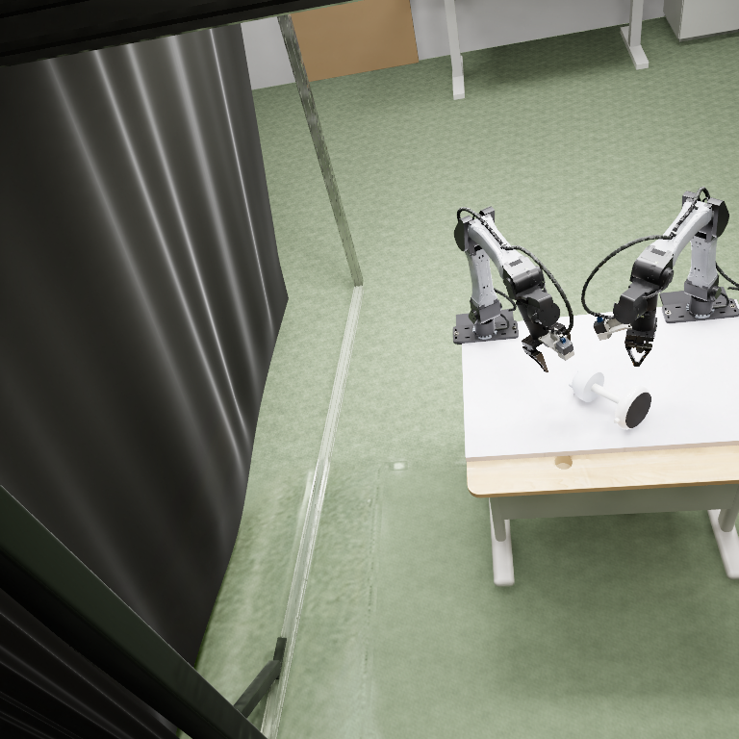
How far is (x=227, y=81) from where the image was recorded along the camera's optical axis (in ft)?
7.824

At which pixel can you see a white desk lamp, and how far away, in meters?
(589, 386), 1.849 meters

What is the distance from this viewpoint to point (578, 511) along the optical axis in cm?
208.8

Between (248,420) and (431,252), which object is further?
(431,252)

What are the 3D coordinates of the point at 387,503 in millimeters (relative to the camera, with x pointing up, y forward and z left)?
(-480, 2480, -64)

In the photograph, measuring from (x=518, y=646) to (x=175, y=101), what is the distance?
184.1cm

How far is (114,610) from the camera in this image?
3.996 feet

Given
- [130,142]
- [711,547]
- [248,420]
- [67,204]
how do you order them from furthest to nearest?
[248,420] → [711,547] → [130,142] → [67,204]

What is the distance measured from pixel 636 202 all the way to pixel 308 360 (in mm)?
1753

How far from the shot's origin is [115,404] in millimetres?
1656

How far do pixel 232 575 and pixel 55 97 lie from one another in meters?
1.656

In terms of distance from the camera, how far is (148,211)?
5.695ft

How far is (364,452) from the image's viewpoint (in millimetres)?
2655

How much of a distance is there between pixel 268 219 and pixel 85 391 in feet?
5.315

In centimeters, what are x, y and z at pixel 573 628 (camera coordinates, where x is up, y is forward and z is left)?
(-76.8, 205.6, -60.3)

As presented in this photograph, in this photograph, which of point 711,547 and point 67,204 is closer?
point 67,204

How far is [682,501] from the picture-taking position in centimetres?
201.4

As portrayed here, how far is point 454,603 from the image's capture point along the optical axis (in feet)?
7.155
